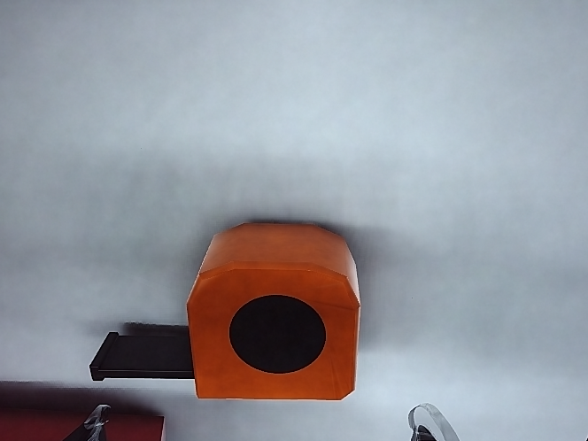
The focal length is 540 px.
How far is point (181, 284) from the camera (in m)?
0.17
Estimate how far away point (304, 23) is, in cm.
13.4
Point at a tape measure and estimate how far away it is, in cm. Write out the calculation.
Position in the image: (243, 337)
Opposite edges: (224, 398), (226, 230)
Span in pixels = sqrt((226 - 224)^2 + (398 - 230)^2) = 168 px
Physical span ≈ 4.8 cm
Depth = focal length * physical span / span in pixels = 540 * 4.8 / 168 = 15.4 cm
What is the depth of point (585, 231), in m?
0.16
